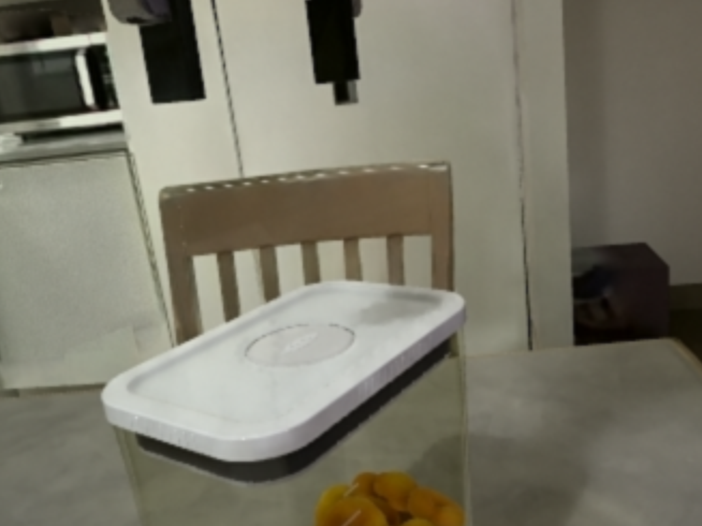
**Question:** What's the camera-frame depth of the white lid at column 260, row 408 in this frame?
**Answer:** 10.4 inches.

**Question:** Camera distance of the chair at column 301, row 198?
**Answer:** 39.8 inches.

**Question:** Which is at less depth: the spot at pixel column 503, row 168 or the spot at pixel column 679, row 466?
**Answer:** The spot at pixel column 679, row 466.

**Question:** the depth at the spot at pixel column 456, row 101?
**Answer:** 75.9 inches.

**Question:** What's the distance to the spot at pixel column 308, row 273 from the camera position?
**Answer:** 40.2 inches.

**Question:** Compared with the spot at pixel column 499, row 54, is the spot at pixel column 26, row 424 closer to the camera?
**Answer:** Yep.

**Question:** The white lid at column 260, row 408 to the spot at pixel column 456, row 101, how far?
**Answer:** 69.6 inches.

